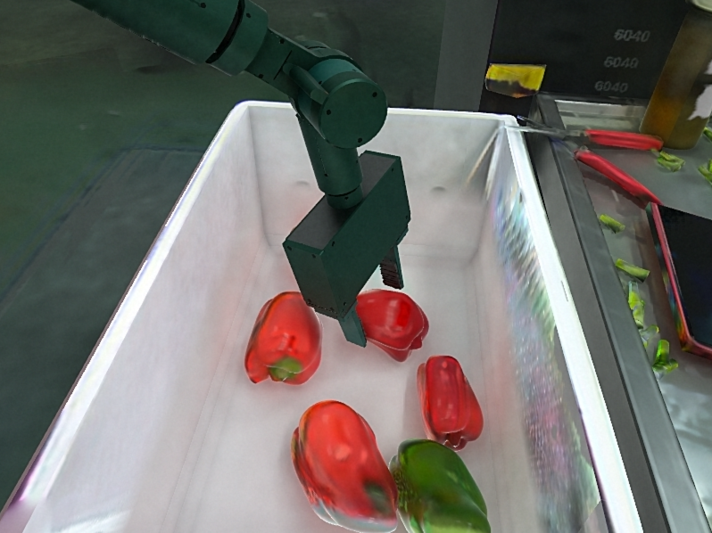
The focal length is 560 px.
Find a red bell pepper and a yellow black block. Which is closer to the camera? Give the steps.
Red bell pepper: pixel (404, 320), depth ≈ 61.8 cm
Yellow black block: pixel (510, 85), depth ≈ 69.7 cm
Depths: 61.8 < 69.7
Closer to the camera: red bell pepper
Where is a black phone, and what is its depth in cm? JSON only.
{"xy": [690, 258], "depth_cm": 47.2}
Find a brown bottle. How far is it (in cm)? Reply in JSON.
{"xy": [681, 77], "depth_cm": 61.3}
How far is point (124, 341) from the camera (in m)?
0.39
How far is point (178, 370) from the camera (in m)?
0.49
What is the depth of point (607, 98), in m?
0.72
